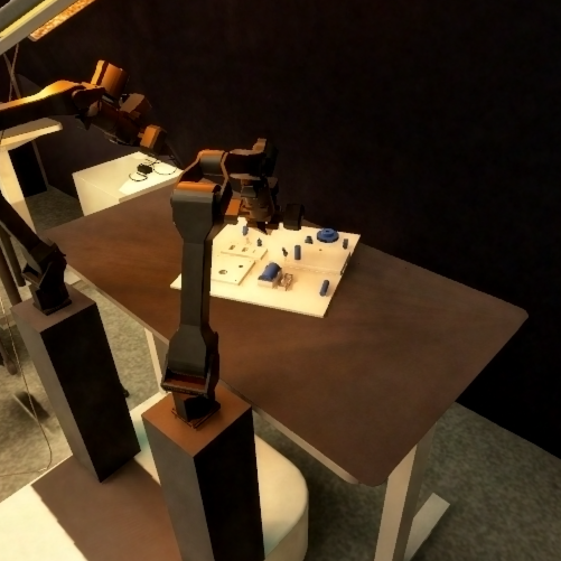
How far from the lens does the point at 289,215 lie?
111.6 cm

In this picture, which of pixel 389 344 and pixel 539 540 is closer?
pixel 389 344

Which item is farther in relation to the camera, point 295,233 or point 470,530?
point 470,530

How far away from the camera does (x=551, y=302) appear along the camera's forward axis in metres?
1.511

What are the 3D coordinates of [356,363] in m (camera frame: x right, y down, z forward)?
(0.150, 0.164, 0.965)

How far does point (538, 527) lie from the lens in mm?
1539

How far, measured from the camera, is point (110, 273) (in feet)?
4.122

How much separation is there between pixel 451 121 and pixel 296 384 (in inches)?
35.76

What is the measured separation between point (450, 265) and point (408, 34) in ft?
2.481

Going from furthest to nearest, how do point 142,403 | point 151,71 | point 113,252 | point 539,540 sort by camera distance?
point 151,71
point 142,403
point 539,540
point 113,252

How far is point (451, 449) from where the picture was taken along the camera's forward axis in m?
1.791

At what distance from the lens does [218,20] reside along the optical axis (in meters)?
1.819

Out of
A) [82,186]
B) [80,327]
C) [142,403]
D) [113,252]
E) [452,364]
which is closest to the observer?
[452,364]

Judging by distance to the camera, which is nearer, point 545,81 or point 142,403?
point 545,81

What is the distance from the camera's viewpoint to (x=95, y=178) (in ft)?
7.950

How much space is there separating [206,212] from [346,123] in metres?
1.054

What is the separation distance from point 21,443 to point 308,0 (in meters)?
1.846

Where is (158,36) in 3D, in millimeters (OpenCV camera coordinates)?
(-508, -1015, 2087)

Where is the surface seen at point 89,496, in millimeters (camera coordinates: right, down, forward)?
(-529, 598, 1353)

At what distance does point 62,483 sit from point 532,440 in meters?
1.603

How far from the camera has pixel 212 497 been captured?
89.2 centimetres

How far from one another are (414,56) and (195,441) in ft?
3.768

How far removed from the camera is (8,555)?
122.4 centimetres
